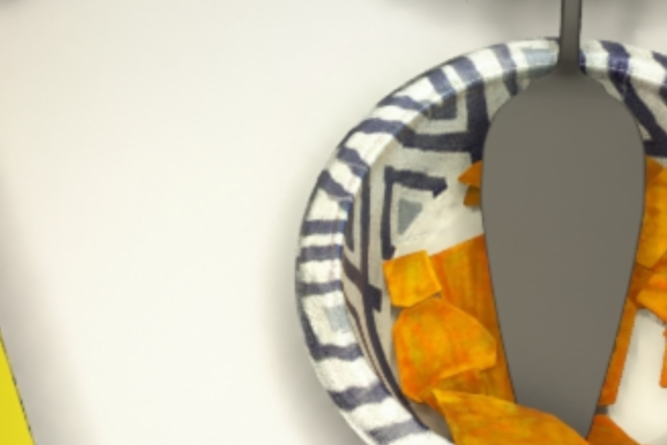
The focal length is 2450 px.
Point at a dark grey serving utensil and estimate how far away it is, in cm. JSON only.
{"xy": [586, 171], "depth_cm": 70.2}
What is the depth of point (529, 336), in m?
0.69
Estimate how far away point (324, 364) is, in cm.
67.1
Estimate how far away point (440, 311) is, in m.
0.70
